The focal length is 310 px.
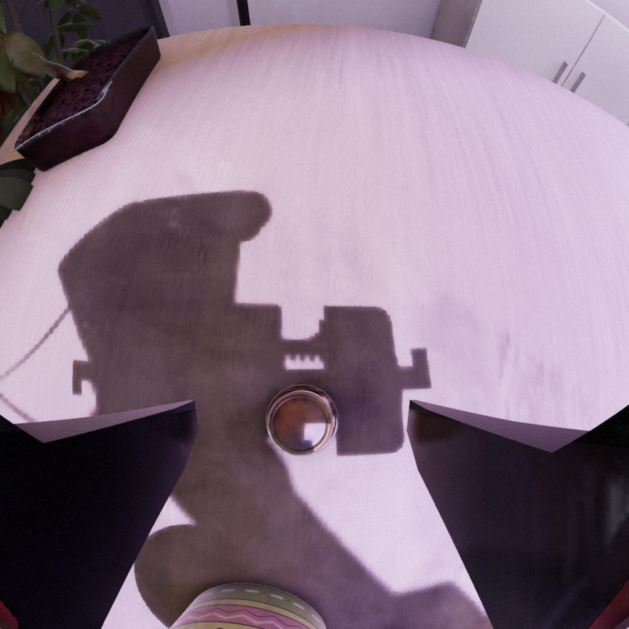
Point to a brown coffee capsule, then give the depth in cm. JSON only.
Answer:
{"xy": [291, 423], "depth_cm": 10.1}

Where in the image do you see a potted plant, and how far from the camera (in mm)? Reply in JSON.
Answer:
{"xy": [109, 93], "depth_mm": 157}

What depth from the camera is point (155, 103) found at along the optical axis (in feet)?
0.633

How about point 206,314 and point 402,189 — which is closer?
point 206,314

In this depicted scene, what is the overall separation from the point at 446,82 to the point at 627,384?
0.279 meters

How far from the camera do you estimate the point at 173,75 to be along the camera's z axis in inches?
8.09

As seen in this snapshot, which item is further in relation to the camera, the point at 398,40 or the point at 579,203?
the point at 398,40

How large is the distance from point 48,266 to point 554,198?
1.166ft

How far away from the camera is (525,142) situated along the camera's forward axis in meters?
0.186

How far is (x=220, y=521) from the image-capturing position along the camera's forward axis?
11.6 cm

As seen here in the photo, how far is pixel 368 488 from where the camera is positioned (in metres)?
0.122

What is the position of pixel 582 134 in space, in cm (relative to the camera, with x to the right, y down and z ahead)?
(28.1, -18.9, 20.1)

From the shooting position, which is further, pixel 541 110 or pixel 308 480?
pixel 541 110

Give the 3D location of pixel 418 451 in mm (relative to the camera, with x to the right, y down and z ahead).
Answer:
(28, 37, 76)

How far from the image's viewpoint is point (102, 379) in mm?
133

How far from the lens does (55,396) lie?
129mm

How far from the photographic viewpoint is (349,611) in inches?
4.02

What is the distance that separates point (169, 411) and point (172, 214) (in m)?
0.129

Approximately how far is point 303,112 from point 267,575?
0.271 m
